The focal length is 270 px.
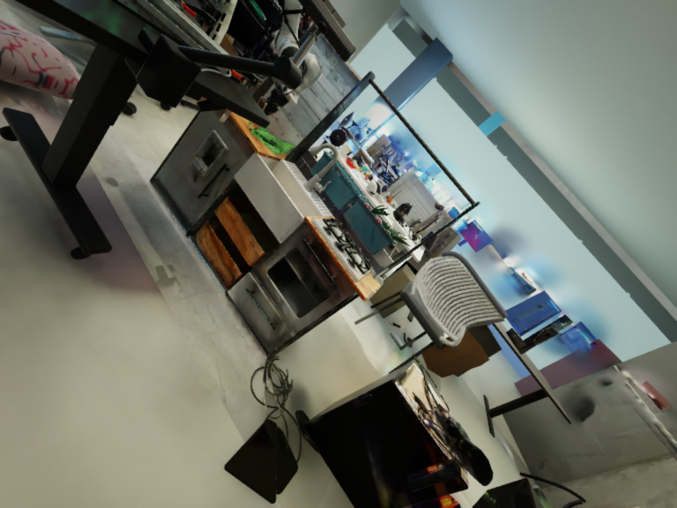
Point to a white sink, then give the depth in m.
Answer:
[278, 212], 1.080 m

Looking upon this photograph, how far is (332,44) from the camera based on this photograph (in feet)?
2.180

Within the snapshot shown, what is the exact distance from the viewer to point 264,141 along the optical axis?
3.907ft

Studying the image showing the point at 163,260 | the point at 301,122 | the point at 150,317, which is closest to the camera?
the point at 150,317

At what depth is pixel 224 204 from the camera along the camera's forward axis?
1.194 metres

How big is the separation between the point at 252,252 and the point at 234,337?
0.371 meters

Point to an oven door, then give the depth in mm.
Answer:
(314, 271), 1083 mm

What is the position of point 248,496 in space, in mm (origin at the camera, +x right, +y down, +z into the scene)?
(-283, 760, 845)

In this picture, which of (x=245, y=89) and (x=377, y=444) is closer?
(x=245, y=89)

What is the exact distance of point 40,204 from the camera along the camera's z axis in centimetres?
90.4

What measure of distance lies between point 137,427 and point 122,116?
155.1 cm

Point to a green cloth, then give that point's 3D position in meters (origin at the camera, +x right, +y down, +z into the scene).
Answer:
[264, 136], at (-0.316, -0.506, 1.160)

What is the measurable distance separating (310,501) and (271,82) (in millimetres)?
1743

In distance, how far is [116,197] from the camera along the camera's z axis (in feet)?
3.732

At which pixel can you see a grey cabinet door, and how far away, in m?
(211, 160), 1.211 m

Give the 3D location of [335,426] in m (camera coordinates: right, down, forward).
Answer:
(-0.012, 0.688, 1.078)

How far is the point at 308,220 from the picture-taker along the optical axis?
1037mm

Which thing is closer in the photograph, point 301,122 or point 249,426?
point 249,426

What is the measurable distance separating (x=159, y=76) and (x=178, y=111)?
1.856 metres

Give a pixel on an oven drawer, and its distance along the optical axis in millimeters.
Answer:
[264,311], 1142 millimeters

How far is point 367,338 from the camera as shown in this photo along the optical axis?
2038 mm

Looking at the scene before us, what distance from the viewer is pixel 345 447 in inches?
42.29
